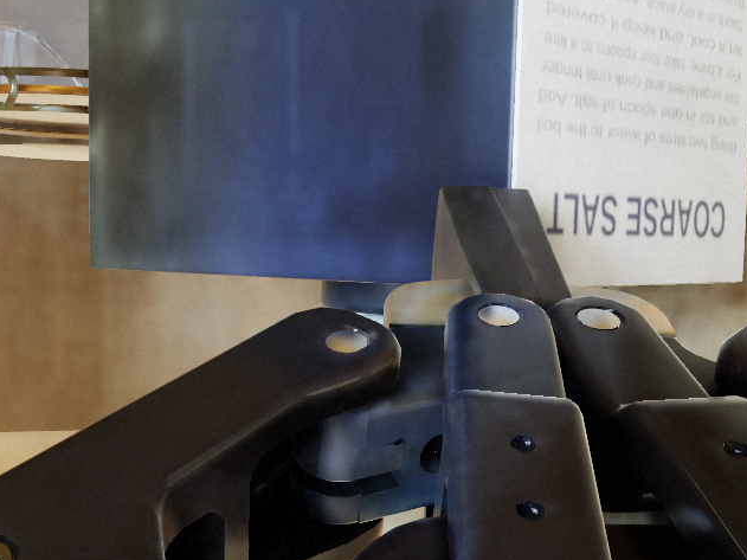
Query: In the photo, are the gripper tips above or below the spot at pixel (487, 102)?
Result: below
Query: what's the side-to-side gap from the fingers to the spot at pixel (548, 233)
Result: 1.3cm right
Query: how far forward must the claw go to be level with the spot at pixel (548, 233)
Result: about 0.7cm
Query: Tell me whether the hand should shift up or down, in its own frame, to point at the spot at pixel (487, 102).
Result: up
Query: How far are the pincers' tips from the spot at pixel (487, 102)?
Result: about 2.4cm
